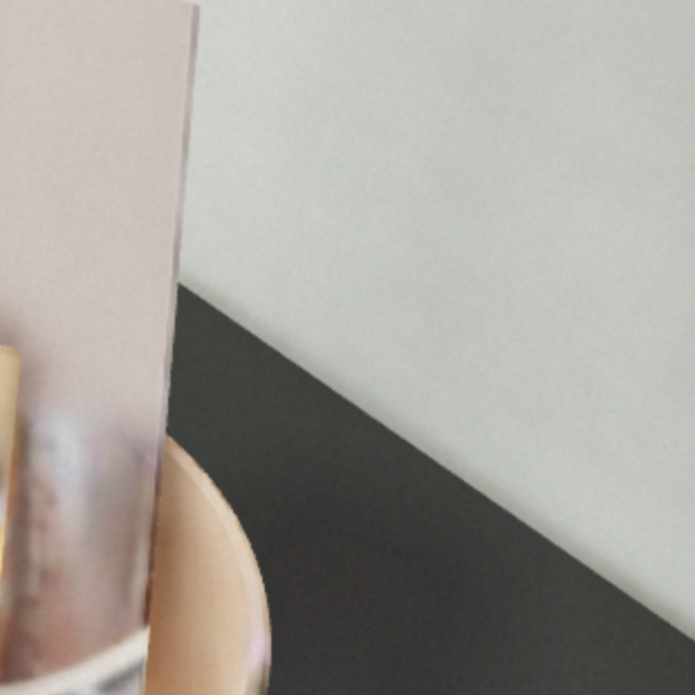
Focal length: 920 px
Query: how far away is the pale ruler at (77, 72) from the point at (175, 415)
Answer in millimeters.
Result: 159mm.
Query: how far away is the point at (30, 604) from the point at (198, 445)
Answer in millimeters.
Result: 123mm.
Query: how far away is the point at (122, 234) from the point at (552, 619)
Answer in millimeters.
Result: 172mm.
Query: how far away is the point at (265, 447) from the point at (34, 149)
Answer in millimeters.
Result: 153mm.
